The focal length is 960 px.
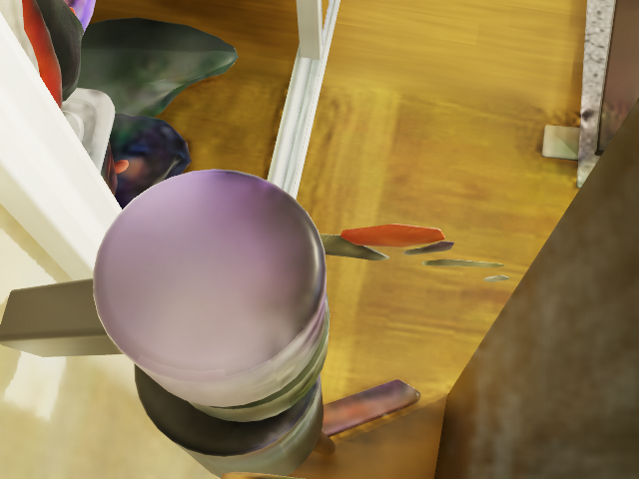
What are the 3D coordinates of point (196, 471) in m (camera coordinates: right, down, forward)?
(-0.157, 0.296, 1.226)

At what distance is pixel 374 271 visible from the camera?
1.972m

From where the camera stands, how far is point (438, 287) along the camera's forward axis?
1958 millimetres

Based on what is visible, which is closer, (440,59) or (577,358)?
(577,358)

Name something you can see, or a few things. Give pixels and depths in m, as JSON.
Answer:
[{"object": "purple cylinder", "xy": [239, 272], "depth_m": 0.342}]

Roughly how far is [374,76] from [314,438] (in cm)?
160.3

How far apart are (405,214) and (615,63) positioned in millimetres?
538

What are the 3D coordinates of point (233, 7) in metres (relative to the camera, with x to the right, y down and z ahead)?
(-0.196, -0.527, 2.182)

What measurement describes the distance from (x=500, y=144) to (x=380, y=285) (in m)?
0.410

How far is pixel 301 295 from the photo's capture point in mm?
340

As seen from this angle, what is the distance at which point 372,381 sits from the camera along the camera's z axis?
189.9cm

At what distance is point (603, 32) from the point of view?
2130 mm

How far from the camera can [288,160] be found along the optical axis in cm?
204.7

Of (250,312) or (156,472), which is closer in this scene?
(250,312)

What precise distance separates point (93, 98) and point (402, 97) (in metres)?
0.708

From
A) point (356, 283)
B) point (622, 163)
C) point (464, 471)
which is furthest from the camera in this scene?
point (356, 283)

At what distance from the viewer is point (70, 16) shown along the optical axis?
122.9 cm

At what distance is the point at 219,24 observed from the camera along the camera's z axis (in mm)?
2168
